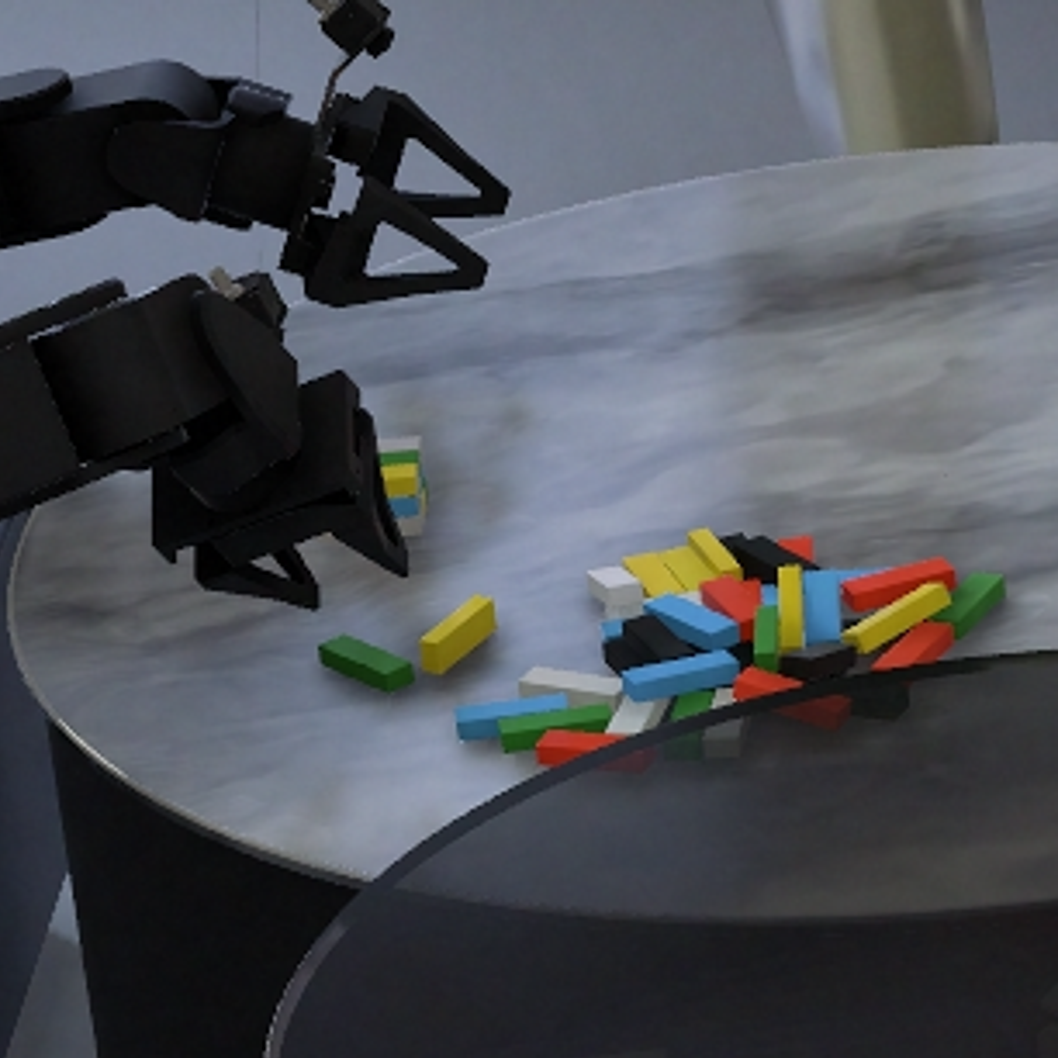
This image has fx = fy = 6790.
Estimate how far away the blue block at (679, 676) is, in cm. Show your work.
Actual size ≈ 5.5 cm
Edges: (623, 688), (739, 664)
Apparent size = sqrt((739 - 623)^2 + (688 - 664)^2) = 118 px
Distance = focal length * actual size / apparent size = 6790 * 5.5 / 118 = 316.5 cm
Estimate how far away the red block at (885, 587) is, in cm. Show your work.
Actual size ≈ 5.4 cm
Edges: (844, 598), (954, 571)
Apparent size = sqrt((954 - 844)^2 + (598 - 571)^2) = 113 px
Distance = focal length * actual size / apparent size = 6790 * 5.4 / 113 = 324.5 cm
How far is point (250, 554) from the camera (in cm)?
304.5
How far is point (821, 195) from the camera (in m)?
3.633
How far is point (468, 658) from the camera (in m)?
3.150
